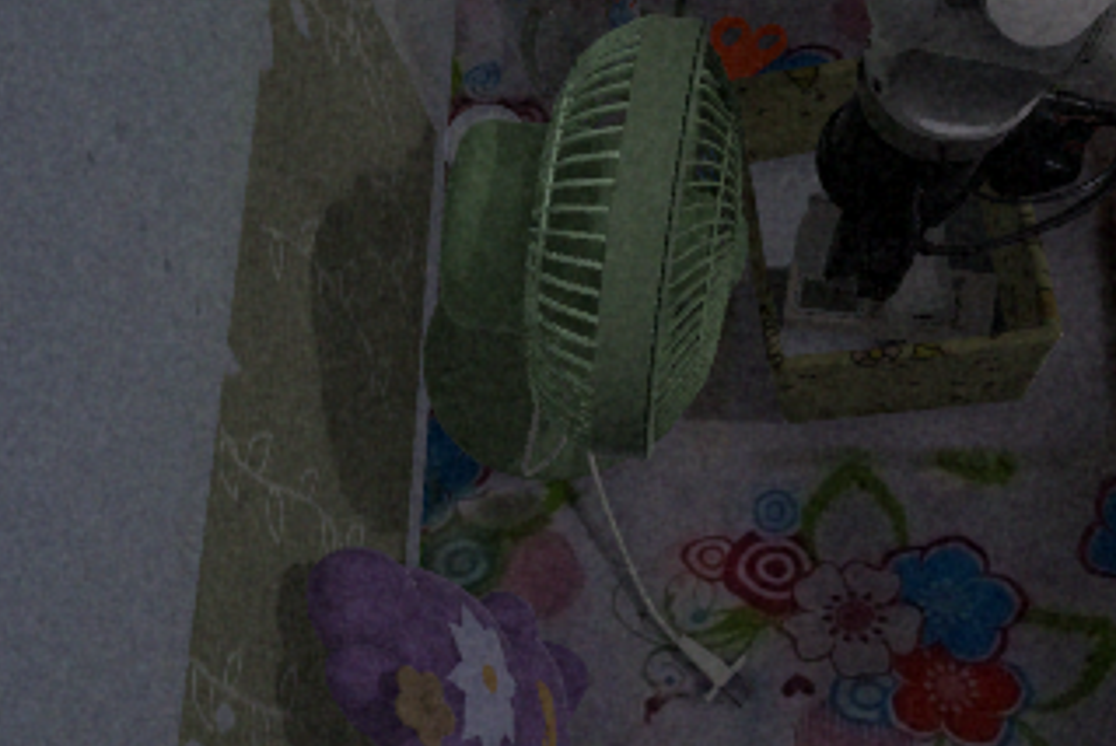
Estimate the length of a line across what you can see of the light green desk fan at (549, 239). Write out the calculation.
True span ≈ 15.4 cm
Edges: (441, 224), (745, 267)
Span in the image = √((745 − 441)² + (267 − 224)²) = 307 px
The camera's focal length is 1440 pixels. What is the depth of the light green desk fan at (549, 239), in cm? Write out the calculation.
Distance from the camera = focal length × true span ÷ span in the image = 1440 × 15.4 ÷ 307 = 72.2 cm
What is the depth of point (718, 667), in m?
0.867
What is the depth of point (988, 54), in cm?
59.9
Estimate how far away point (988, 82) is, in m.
0.652
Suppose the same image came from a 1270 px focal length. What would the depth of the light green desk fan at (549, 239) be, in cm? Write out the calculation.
Distance from the camera = focal length × true span ÷ span in the image = 1270 × 15.4 ÷ 307 = 63.7 cm
